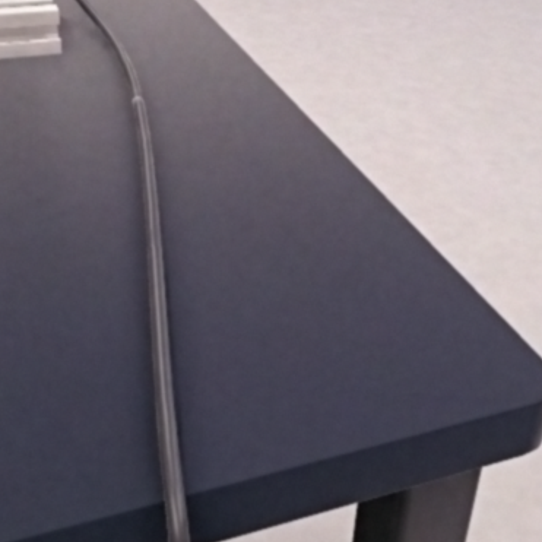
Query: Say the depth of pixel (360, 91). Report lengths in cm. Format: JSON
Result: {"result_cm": 205.7}
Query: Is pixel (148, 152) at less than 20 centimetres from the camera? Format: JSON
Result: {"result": false}
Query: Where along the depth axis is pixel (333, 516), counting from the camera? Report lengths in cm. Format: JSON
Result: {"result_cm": 106.4}
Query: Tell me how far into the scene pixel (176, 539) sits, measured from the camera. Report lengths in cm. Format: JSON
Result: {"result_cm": 19.6}
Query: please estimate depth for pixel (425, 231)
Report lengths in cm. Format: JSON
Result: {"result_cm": 157.9}
